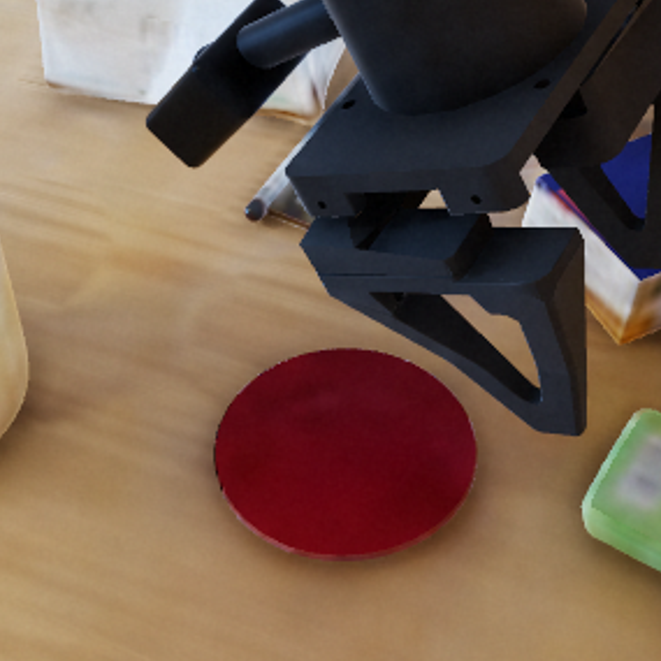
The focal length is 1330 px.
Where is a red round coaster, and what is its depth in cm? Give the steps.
Position in the image: (321, 488)
Edge pixels: (213, 454), (477, 454)
Size in pixels = 477 - 213 = 264 px
Real size ≈ 8.5 cm
Distance = focal length · real size / size in pixels = 1330 · 8.5 / 264 = 42.8 cm
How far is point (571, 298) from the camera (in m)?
0.311
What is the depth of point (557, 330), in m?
0.312
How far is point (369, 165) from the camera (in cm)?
31.6
